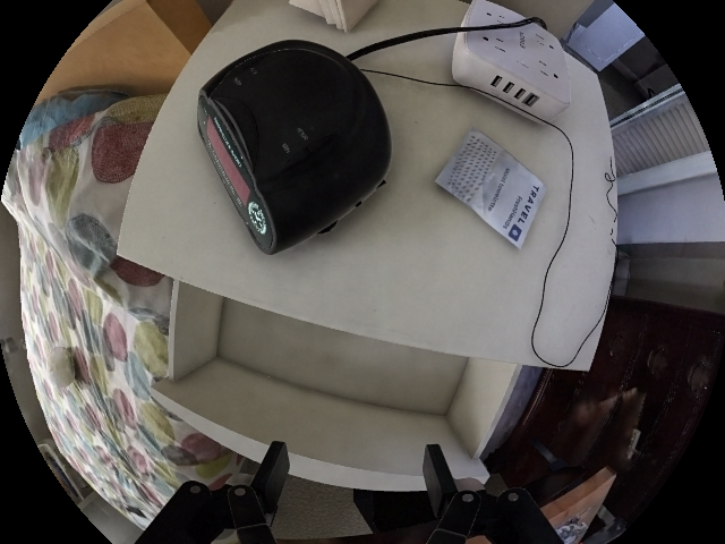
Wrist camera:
From where this photo was taken, how far away is the white packet near <479, 176>? Report lengths in centimetres. Digits only.
=> 15
Find the depth of the black radio alarm clock near <310, 134>. Report lengths in centimetres. Digits only.
=> 11
Give me the range from the camera to point <179, 355>. Report lengths in centimetres. Digits only.
=> 25
What's farther from the viewpoint: point <199, 434> or point <330, 166>?
=> point <199, 434>
whats closer to the camera point <281, 190> or point <431, 109>
=> point <281, 190>
What's the length of the vector from the white packet near <479, 176> to the black radio alarm clock near <310, 134>? Report lengths in centimetres. Digits only.
=> 11
Which has more distance from the camera: point <248, 438> or point <475, 73>?
=> point <248, 438>
